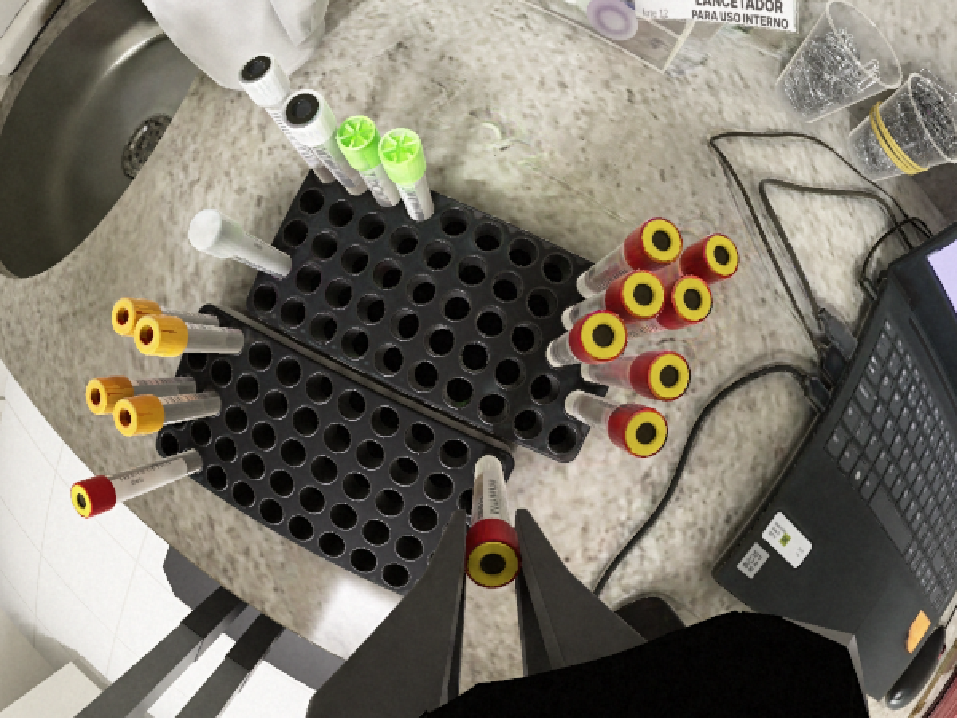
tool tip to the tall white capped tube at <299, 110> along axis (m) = 0.058
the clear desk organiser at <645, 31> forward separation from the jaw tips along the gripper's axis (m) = 0.179
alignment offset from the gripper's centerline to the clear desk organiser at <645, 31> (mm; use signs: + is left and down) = -99, -178
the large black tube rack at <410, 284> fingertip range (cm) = 12.5
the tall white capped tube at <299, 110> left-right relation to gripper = left
